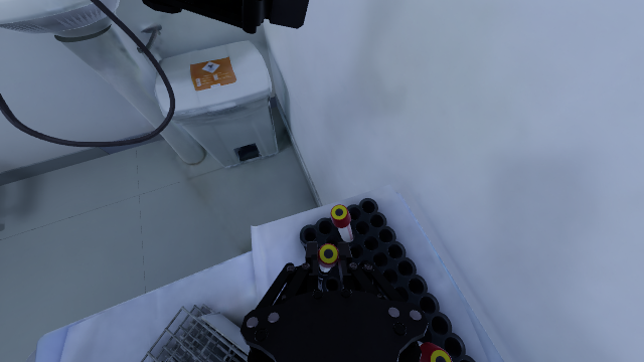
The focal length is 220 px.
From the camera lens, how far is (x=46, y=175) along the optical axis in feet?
3.765

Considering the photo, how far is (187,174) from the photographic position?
1168 mm

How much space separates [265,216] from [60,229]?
3.058 feet

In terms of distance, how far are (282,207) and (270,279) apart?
878 millimetres

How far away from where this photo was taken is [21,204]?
3.531 ft

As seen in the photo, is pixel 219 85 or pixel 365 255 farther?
pixel 219 85

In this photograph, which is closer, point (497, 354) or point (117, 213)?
point (497, 354)

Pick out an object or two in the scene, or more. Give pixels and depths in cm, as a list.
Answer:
- red-capped tube [340,221]: 18.3 cm
- white bin [222,95]: 76.7 cm
- grey wire rack [227,331]: 19.0 cm

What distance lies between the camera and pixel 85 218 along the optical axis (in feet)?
3.454

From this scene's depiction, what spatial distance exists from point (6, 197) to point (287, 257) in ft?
5.661

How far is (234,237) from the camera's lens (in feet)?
3.375

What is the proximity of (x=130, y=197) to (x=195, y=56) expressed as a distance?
2.523 feet

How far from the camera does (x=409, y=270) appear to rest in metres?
0.230

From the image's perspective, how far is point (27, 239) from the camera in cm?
100.5

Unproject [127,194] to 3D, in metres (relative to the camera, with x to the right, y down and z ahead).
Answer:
(-0.970, 0.068, 1.111)

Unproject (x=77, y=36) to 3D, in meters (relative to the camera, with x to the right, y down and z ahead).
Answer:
(-0.674, -0.399, 0.616)

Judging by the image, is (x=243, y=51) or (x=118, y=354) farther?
(x=243, y=51)

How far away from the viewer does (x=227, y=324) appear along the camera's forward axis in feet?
0.672
